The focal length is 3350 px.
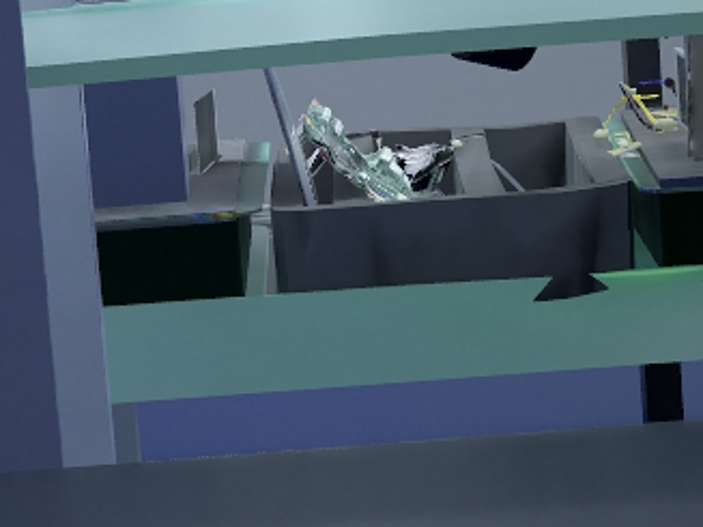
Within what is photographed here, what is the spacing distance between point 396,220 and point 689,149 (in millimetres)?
341

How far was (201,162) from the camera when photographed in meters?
3.845

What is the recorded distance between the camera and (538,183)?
4.127m

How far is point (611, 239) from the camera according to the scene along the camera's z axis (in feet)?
11.701

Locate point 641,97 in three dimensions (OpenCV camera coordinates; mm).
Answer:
(338, -193, 3910)

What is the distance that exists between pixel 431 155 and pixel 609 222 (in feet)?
1.610

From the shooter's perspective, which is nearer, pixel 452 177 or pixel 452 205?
pixel 452 205

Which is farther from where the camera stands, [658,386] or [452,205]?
[658,386]

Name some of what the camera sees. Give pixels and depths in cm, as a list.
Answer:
- long thin blue-grey bar (274,91): 364.6 cm

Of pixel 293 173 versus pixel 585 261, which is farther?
pixel 293 173

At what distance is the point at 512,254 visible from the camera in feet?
11.707

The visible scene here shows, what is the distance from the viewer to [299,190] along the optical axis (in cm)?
370.9

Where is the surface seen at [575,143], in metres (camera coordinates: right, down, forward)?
(0.263, -0.141, 3.941)

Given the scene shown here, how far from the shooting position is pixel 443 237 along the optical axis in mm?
3569

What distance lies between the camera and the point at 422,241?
11.715 ft

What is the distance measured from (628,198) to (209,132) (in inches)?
22.67

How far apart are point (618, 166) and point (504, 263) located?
22.4cm

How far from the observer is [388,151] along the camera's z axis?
3840 mm
